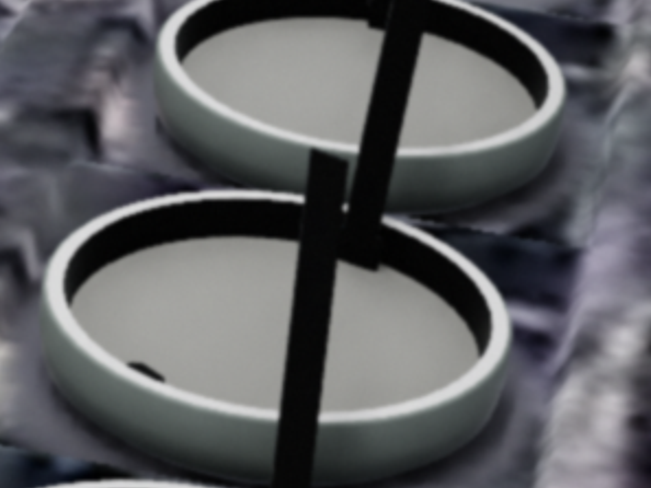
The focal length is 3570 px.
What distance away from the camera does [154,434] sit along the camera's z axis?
346mm

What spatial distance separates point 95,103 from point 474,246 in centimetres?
5.0

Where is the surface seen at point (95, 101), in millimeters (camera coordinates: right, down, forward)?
(-27, -17, 413)

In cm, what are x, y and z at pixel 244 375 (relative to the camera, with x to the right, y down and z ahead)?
(-0.8, 1.3, 35.8)

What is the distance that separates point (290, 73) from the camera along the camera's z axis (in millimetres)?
421

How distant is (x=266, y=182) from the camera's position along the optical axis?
39.9 centimetres

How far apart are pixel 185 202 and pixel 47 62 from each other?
47 millimetres

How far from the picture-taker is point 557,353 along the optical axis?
0.379m

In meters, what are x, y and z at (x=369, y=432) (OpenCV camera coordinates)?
(0.004, 0.018, 0.345)

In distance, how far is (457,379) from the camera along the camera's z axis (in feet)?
1.188

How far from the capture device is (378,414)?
0.346 metres

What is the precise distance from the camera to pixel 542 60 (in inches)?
16.61

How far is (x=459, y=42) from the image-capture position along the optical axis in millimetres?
434

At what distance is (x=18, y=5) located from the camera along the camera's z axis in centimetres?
44.0
